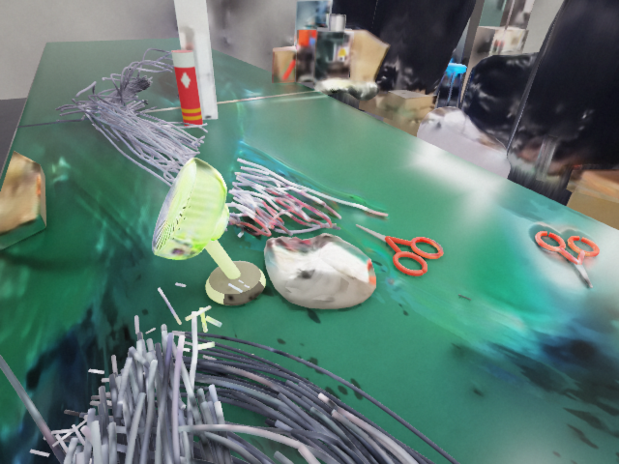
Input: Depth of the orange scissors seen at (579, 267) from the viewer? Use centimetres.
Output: 56 centimetres
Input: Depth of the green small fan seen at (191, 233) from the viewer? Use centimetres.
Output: 39 centimetres
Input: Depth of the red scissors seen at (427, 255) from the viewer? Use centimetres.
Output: 57 centimetres
